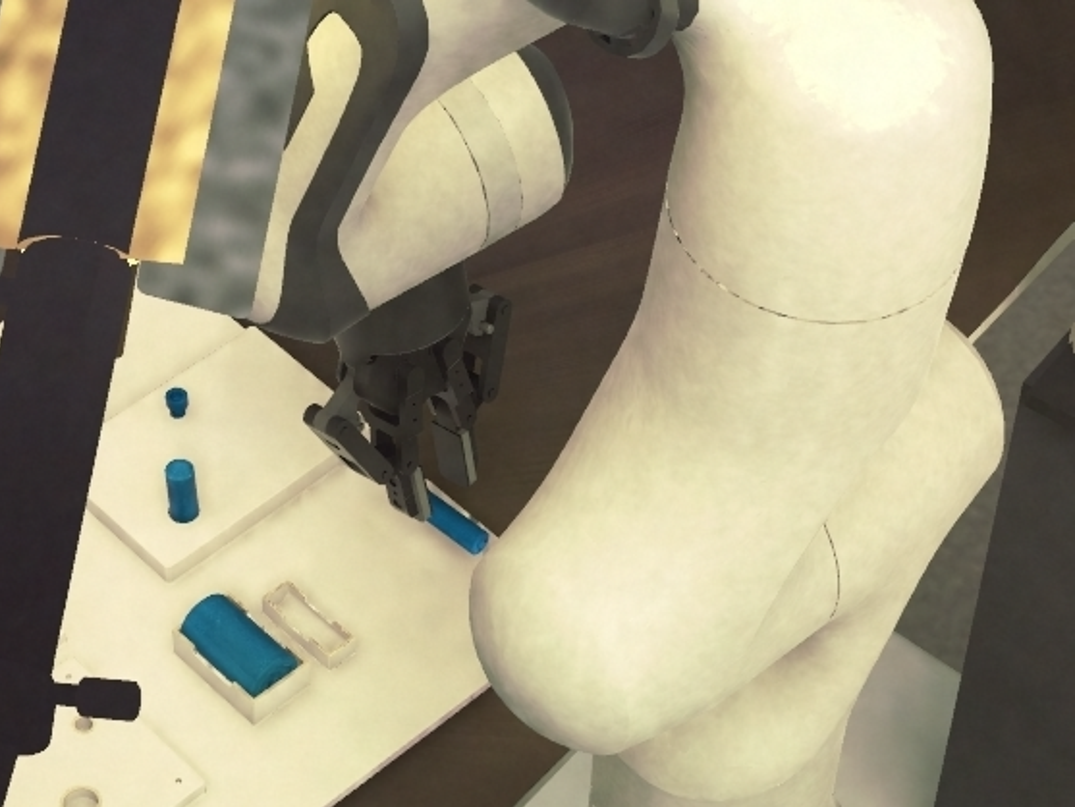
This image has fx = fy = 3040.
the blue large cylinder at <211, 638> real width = 0.03 m
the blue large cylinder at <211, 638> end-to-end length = 0.06 m
